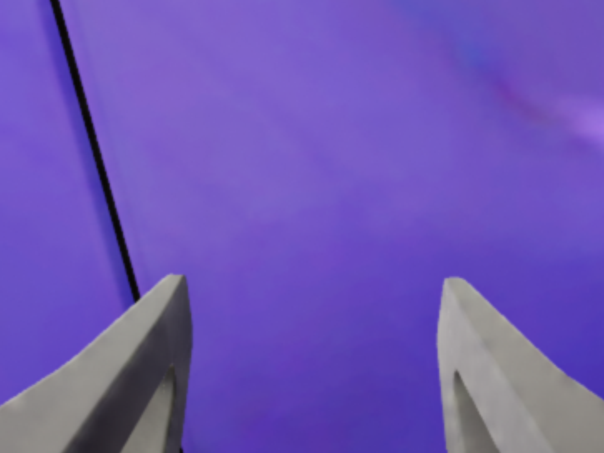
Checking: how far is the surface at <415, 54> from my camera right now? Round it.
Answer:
17 centimeters
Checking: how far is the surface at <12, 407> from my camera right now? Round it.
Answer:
8 centimeters
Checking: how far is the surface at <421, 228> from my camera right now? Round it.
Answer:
18 centimeters
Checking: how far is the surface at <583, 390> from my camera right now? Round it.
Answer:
8 centimeters
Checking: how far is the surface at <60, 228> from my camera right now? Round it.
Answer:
18 centimeters
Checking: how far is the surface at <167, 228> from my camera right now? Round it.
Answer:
18 centimeters
